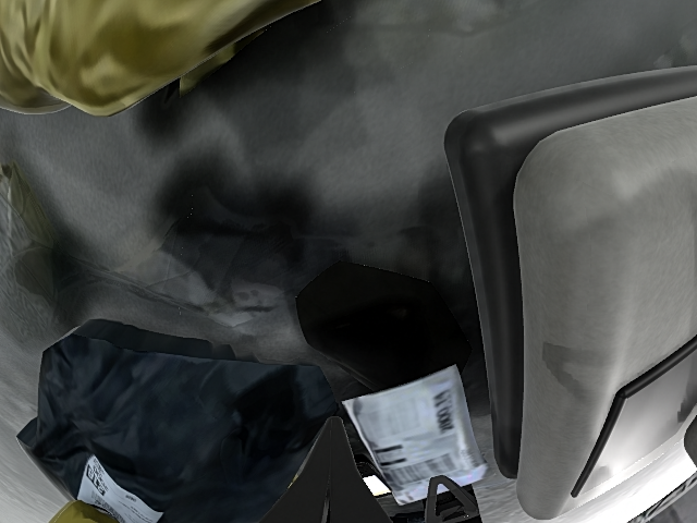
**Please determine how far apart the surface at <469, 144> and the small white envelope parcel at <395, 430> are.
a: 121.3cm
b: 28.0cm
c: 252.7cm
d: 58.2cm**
b

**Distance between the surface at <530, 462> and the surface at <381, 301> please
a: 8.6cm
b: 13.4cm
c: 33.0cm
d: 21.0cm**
d

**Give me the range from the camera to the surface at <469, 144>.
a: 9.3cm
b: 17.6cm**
b

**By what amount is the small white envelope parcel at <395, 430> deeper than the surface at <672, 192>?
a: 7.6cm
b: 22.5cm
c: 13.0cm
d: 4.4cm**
b

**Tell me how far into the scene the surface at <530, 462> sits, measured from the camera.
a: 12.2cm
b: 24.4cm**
b

